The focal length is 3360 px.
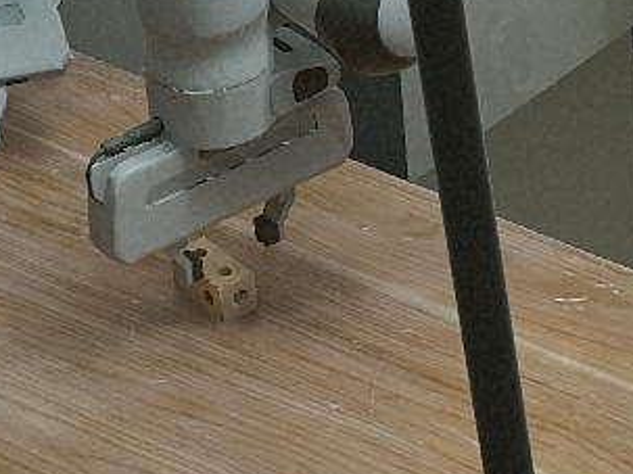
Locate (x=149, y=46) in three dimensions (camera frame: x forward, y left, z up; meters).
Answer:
(2.232, 0.111, 0.126)

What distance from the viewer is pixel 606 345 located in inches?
90.29

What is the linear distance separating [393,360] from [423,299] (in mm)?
72

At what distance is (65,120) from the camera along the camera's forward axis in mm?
2583

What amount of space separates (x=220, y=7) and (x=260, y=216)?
22.3cm

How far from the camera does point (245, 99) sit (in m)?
2.232

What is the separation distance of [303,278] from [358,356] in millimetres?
103

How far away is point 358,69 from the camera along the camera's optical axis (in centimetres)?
219.9

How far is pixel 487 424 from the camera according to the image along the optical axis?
1.241m

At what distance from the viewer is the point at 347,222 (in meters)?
2.439

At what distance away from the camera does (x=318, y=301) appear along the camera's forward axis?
236.1 cm

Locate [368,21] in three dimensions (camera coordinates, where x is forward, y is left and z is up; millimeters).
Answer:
(2161, -33, 138)

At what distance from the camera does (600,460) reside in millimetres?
2192

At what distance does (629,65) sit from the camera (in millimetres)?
4216

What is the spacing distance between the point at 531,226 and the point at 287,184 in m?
1.639

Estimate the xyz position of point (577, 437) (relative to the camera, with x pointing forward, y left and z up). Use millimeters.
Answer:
(2214, -172, -132)
